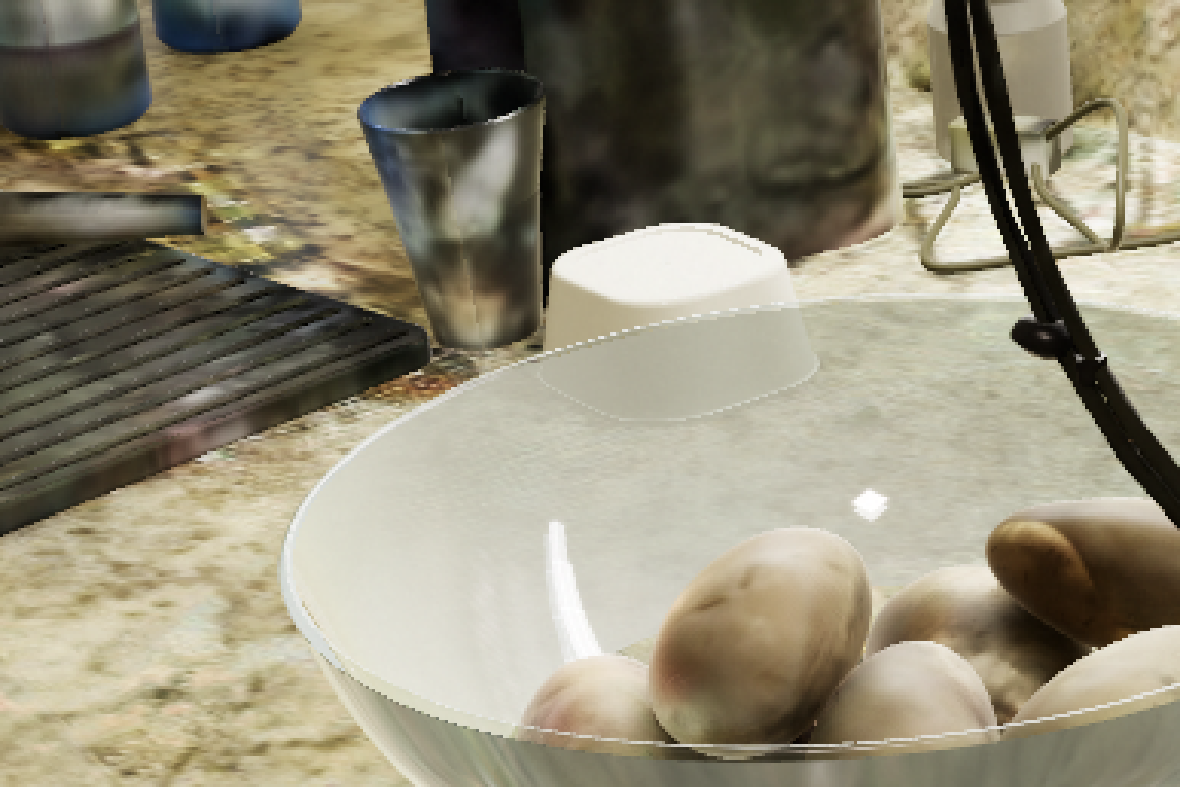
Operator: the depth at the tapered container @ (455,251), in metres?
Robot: 1.40
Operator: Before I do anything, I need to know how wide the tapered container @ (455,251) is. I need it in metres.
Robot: 0.05
